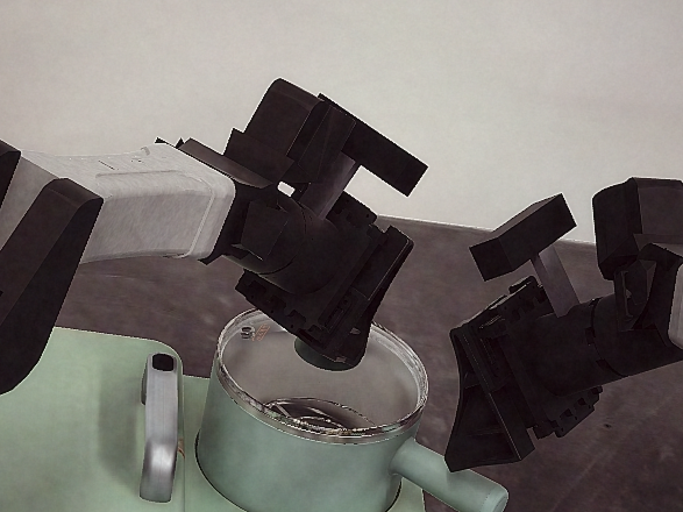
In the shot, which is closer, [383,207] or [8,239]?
[8,239]

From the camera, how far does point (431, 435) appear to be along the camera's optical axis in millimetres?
2148

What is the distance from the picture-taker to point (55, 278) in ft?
4.874

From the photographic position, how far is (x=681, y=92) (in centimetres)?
239.0

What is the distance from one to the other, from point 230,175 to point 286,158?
0.060 meters

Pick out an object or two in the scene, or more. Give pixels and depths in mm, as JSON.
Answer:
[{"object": "green pot", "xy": [304, 486], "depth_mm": 1899}]

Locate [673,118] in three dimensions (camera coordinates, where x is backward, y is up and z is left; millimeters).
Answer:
(-2404, 124, -297)

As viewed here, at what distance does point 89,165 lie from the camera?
1554mm

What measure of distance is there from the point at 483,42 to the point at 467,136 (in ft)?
0.315

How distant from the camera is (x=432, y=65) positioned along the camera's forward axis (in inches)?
92.53

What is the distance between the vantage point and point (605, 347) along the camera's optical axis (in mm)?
1770

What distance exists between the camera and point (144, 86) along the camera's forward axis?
2.334 meters

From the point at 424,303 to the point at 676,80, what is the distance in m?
0.308

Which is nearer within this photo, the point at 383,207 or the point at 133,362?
the point at 133,362

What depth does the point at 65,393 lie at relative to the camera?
1.937m

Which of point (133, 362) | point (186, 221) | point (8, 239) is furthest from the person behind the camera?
point (133, 362)

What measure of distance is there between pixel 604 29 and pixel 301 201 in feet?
1.995

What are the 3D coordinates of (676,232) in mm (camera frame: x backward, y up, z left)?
(-1762, 16, -220)
